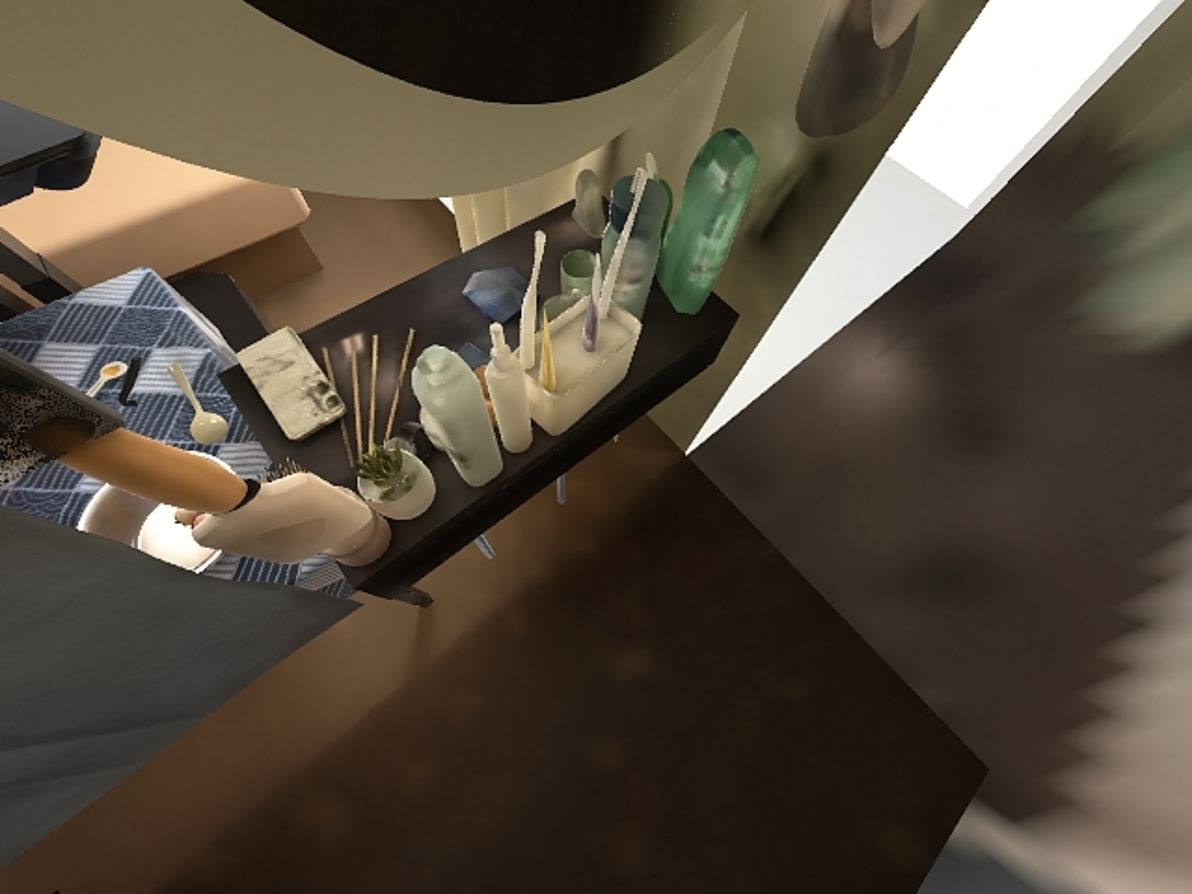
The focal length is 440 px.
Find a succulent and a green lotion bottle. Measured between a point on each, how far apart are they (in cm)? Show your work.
Succulent: pixel (392, 490), depth ≈ 46.2 cm
Green lotion bottle: pixel (431, 382), depth ≈ 36.2 cm
Offset in the image plane ≈ 12.5 cm
Depth offset = 46.2 − 36.2 = 10.0 cm
Distance = √(offset in the image plane² + depth offset²) = √(12.5² + 10.0²) = 16.0 cm
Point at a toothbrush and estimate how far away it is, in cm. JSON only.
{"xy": [529, 338], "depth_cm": 49.6}
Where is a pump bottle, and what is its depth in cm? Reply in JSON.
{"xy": [505, 397], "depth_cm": 45.0}
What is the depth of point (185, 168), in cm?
123.2
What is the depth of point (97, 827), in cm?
100.4
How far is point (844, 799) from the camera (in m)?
1.145
